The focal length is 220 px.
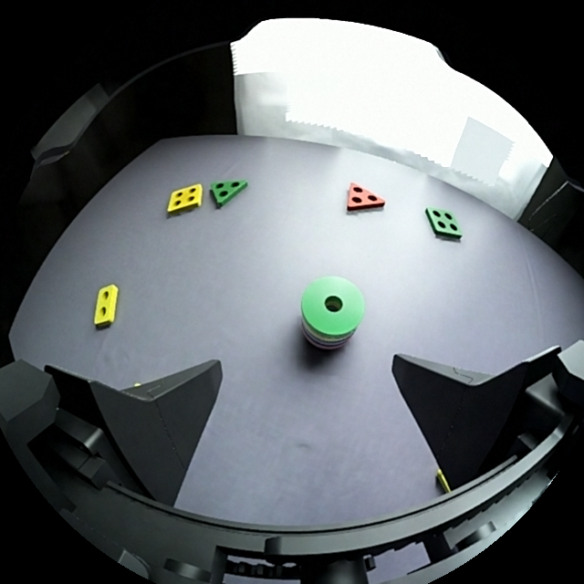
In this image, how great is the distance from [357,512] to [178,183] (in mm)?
449

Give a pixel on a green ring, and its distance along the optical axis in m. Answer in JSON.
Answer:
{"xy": [327, 319], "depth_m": 0.145}

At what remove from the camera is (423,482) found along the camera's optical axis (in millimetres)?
109

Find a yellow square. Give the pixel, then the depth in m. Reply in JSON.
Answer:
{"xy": [179, 199], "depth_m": 0.255}

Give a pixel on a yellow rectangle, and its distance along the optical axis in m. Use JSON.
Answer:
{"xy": [109, 305], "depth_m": 0.183}

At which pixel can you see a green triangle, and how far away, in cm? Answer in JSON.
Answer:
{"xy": [220, 191], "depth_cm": 25.5}

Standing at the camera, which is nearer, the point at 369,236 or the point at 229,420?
the point at 229,420

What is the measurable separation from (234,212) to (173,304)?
12.8 centimetres

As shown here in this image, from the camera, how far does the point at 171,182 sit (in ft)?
0.968

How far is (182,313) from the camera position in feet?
0.613

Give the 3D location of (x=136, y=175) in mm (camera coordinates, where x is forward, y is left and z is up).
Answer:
(328, 315, 236)

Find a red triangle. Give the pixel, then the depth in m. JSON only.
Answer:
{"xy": [364, 199], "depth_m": 0.239}

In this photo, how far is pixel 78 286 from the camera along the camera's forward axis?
0.207m

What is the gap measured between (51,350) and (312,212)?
394 mm

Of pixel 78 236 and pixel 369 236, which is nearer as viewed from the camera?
pixel 369 236

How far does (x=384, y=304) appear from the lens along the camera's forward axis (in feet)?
0.608

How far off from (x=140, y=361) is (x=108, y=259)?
16.5cm

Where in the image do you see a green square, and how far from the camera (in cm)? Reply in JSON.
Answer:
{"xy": [447, 229], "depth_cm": 21.8}

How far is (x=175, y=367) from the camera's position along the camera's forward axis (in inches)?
6.43

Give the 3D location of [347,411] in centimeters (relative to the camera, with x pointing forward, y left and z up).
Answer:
(14.6, -4.1, -8.9)

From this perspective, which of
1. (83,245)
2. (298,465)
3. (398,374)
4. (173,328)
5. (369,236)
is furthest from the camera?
(83,245)

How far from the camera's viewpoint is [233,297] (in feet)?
0.634

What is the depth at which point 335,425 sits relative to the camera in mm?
141
